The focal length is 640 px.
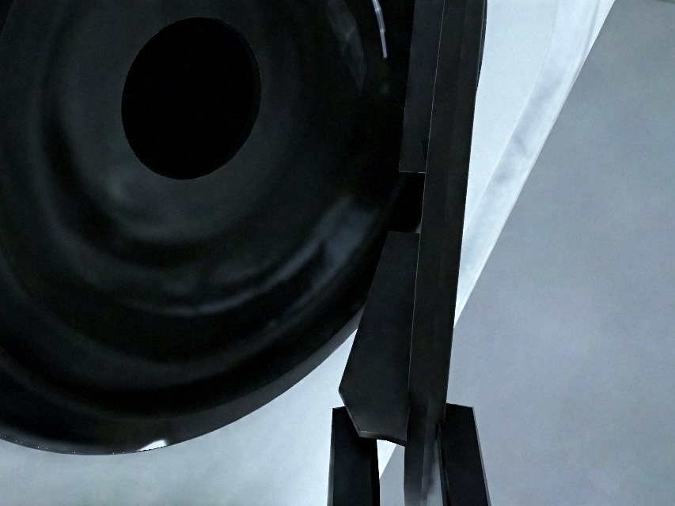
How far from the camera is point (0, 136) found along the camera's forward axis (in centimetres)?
14.4

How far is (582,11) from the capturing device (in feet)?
0.845

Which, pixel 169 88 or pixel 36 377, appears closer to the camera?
pixel 36 377

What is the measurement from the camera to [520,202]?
51.7 centimetres

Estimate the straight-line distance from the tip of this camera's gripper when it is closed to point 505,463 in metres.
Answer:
0.434

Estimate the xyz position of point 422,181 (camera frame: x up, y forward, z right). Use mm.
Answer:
(26, 235, 31)

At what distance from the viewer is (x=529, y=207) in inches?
20.14

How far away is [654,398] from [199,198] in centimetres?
37.6

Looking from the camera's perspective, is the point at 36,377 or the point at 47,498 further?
the point at 47,498

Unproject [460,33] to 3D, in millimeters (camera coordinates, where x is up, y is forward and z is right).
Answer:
(31, 90, 17)

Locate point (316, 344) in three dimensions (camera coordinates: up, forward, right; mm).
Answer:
(-32, 222, -7)

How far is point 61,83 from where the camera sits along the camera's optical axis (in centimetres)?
15.7

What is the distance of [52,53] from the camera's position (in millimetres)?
151

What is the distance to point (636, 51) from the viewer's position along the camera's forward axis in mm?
475

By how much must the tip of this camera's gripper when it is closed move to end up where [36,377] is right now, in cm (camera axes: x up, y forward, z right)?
(0.3, 3.8, -7.8)

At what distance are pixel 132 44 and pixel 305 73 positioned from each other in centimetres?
6.3

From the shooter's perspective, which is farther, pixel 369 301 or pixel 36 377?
pixel 36 377

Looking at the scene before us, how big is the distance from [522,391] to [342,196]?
0.329 m

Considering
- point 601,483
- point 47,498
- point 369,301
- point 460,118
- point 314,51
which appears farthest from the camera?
point 601,483

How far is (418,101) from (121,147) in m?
0.082

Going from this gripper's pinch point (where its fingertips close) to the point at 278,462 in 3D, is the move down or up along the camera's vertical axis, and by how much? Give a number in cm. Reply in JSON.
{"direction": "down", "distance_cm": 5.0}

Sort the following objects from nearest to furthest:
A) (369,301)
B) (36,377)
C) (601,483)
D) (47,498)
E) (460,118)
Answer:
1. (460,118)
2. (369,301)
3. (36,377)
4. (47,498)
5. (601,483)

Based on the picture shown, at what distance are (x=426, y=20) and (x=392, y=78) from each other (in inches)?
2.24

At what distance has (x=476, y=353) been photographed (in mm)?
525

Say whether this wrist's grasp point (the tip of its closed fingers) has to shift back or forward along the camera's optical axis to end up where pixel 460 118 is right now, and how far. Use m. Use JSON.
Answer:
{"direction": "back", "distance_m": 0.021}

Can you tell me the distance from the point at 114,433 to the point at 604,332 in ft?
1.287

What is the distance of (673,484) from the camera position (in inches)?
16.94
